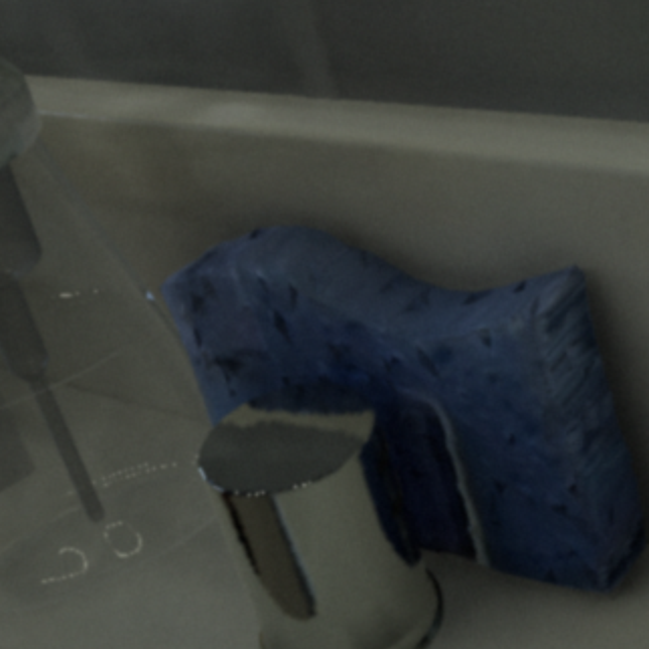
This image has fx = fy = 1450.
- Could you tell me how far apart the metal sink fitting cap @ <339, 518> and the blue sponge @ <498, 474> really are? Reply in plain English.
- The distance from the metal sink fitting cap @ <339, 518> to the blue sponge @ <498, 474> is 4.0 cm.
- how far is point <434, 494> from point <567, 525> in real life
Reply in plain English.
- Taking depth into account, point <567, 525> and point <434, 494> are 3.7 cm apart.
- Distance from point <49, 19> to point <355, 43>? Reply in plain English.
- The Euclidean distance from point <355, 43> to point <49, 19> measures 10.9 cm.
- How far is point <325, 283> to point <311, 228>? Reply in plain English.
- The Euclidean distance from point <325, 283> to point <311, 228> measures 2.2 cm.
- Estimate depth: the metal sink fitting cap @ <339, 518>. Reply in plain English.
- The metal sink fitting cap @ <339, 518> sits 30.6 cm from the camera.
